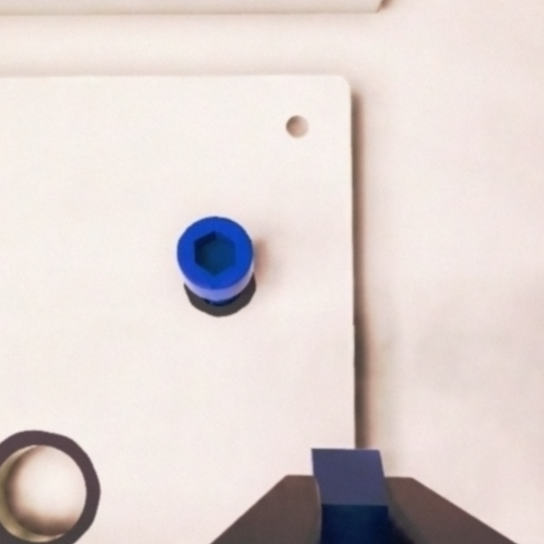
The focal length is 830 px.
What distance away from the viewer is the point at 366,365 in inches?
6.23

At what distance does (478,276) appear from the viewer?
0.161 m

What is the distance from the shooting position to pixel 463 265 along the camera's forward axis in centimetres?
16.1

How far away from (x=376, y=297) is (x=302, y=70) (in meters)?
0.047

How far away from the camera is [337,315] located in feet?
0.495

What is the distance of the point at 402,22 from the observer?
16.9 cm

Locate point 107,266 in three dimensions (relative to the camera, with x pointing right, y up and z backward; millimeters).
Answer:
(-30, 1, -153)

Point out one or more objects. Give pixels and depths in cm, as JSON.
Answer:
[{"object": "blue fastener", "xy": [201, 254], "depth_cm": 13.9}]

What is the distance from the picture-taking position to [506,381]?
0.157m

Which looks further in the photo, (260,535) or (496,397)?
(496,397)

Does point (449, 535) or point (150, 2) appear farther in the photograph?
point (150, 2)

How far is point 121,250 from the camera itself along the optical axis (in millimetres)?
153

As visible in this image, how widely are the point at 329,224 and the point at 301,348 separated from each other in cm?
2.3

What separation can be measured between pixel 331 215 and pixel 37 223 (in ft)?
0.177

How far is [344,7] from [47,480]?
4.23 inches

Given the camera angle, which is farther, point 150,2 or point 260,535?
point 150,2

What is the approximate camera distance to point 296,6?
166 mm

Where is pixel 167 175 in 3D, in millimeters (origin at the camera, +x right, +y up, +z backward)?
(-19, 18, -156)
